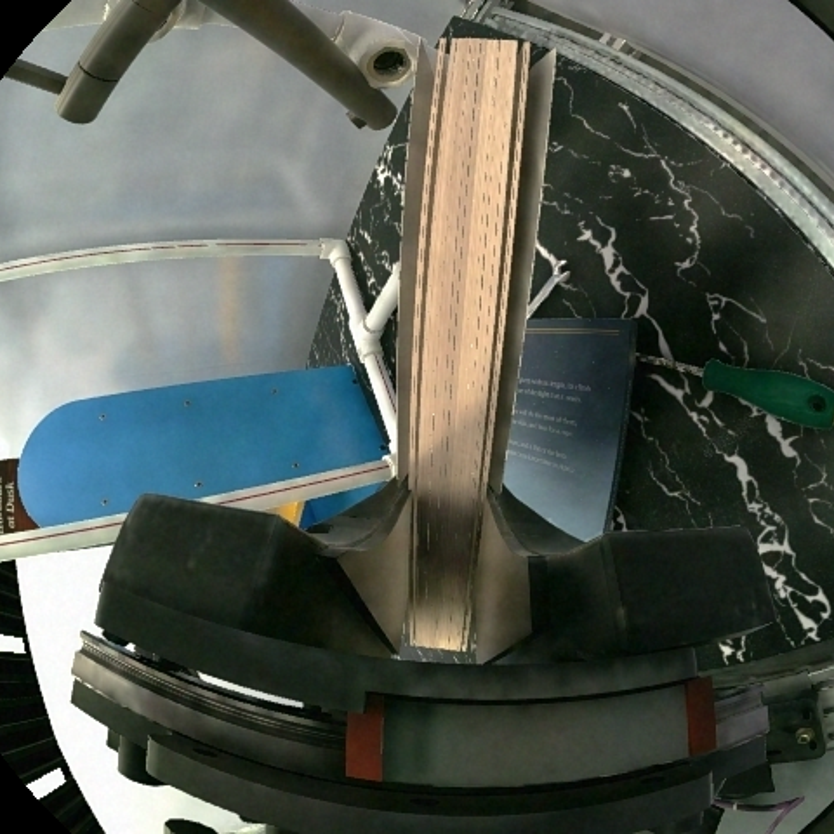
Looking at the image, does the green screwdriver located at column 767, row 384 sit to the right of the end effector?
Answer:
Yes
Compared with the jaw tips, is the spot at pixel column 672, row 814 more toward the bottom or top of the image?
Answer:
The spot at pixel column 672, row 814 is closer to the bottom edge than the jaw tips.
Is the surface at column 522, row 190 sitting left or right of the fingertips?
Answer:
I'd say right.
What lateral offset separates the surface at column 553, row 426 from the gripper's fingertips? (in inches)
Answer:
Maybe 2.7 inches to the right.
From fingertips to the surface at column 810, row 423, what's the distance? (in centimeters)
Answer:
Looks like 18.4 centimeters.
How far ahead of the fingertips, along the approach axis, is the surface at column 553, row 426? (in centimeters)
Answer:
About 9.5 centimeters.
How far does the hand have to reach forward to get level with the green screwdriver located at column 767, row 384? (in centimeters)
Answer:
Estimated 4.2 centimeters.
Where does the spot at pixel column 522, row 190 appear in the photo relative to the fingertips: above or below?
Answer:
The spot at pixel column 522, row 190 appears above the fingertips in the photo.
